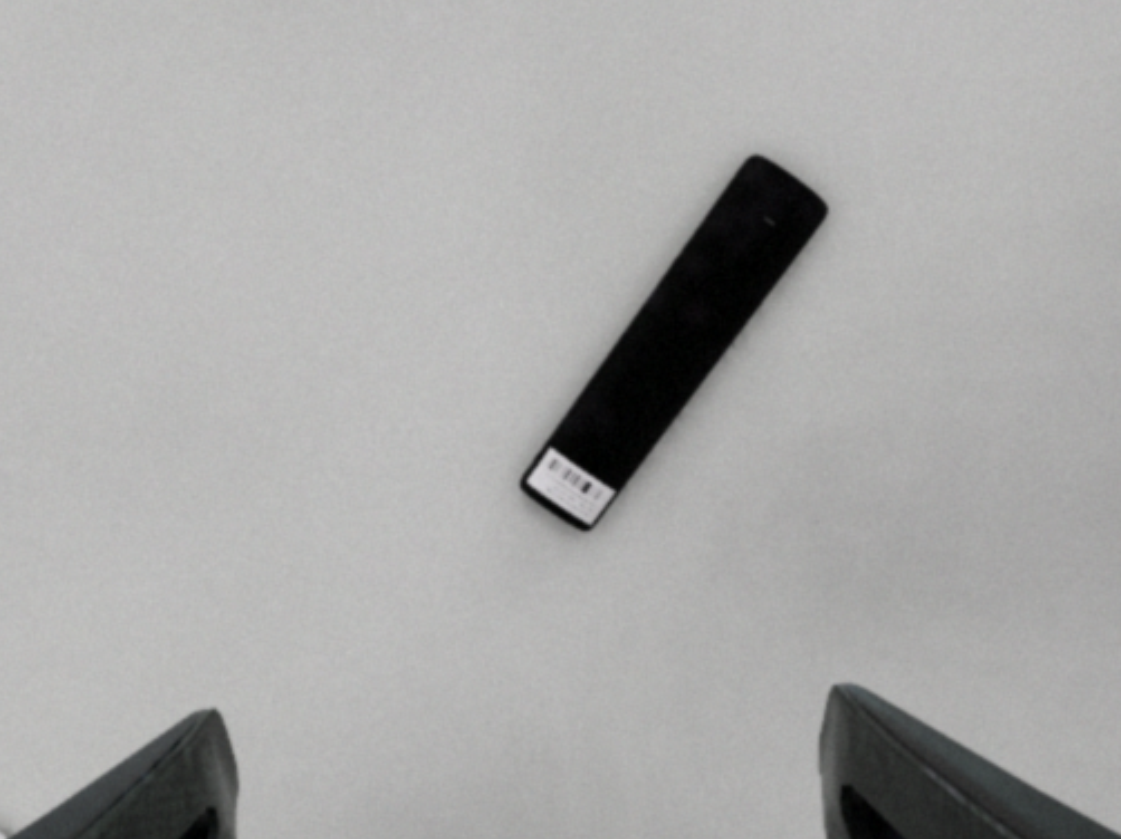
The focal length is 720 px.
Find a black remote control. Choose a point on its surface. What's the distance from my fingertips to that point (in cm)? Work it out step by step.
Where the fingertips would meet: at (520, 744), depth ≈ 9.5 cm
Black remote control: at (764, 215), depth ≈ 25.1 cm
Ahead = object depth - fingertip depth = 25.1 - 9.5 = 15.6 cm
Right of the fingertips ≈ 8.9 cm
Down from the fingertips ≈ -12.7 cm
Total distance = √(ahead² + right² + down²) = √(15.6² + 8.9² + (-12.7)²) = 22.0 cm
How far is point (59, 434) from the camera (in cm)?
30.0
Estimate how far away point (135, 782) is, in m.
0.076
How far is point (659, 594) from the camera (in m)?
0.300
